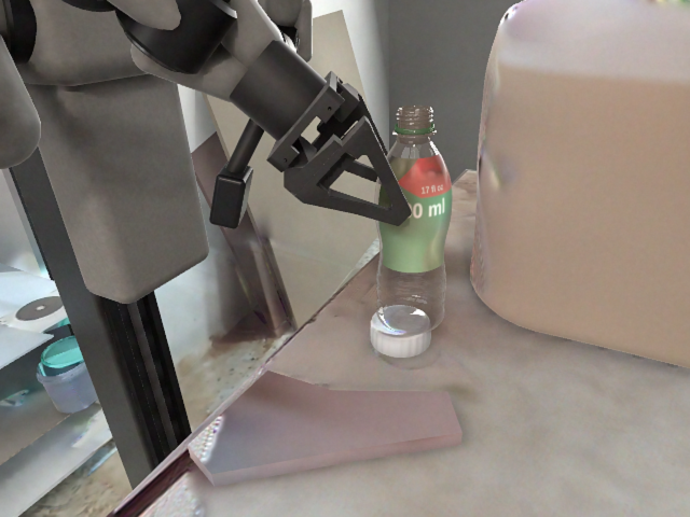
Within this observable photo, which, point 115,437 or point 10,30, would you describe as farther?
point 115,437

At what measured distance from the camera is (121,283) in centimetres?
61.9

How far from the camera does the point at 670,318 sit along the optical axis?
381 mm

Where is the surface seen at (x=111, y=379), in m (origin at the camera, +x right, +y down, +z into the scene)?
(-0.396, 0.206, 0.818)

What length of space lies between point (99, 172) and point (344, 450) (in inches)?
16.97

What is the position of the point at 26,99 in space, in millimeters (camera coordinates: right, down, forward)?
(-284, -142, 430)

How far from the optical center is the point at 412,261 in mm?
387

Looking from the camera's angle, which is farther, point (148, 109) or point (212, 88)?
point (148, 109)

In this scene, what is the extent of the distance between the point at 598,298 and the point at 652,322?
0.04 m

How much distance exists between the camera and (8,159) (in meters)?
0.43

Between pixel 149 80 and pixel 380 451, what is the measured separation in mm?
511

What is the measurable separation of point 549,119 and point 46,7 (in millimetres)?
462

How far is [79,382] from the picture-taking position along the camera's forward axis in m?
1.31

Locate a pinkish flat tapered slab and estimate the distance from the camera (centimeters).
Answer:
(234,447), 33.4 centimeters

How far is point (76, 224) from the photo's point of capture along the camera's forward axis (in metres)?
0.60

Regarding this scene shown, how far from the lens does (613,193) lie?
0.36 meters

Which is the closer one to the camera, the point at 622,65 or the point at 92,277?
the point at 622,65

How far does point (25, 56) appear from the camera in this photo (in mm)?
475

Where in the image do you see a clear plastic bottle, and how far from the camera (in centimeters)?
(422, 247), 38.0 centimeters
